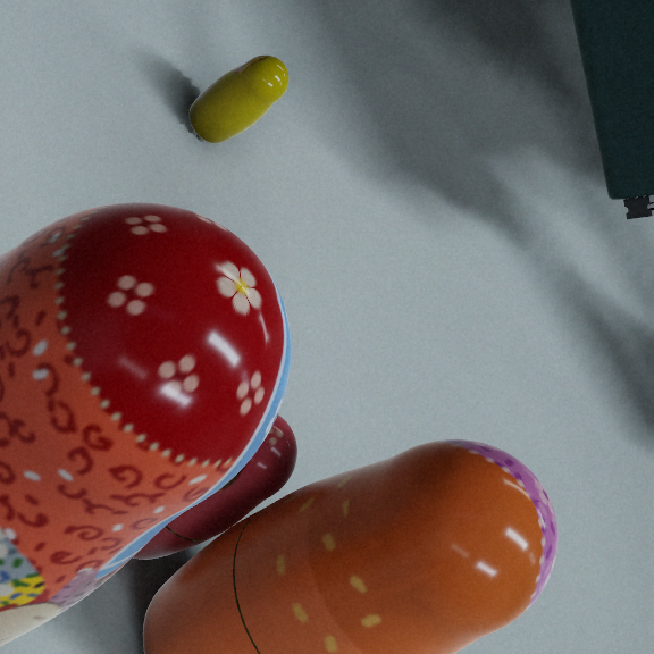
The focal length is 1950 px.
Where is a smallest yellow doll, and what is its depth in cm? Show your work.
Pixel: (223, 116)
Edge pixels: (194, 130), (285, 65)
Apparent span = √((285 − 194)² + (130 − 65)²) = 112 px
True span ≈ 2.8 cm
Depth = focal length × true span ÷ apparent span = 1950 × 2.8 ÷ 112 = 48.8 cm
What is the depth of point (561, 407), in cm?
52.5
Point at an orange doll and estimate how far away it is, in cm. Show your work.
Pixel: (461, 554)
Edge pixels: (243, 617), (552, 508)
Apparent span = √((552 − 243)² + (617 − 508)²) = 328 px
True span ≈ 6.1 cm
Depth = focal length × true span ÷ apparent span = 1950 × 6.1 ÷ 328 = 36.3 cm
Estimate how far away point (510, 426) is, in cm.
50.8
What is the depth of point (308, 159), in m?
0.503
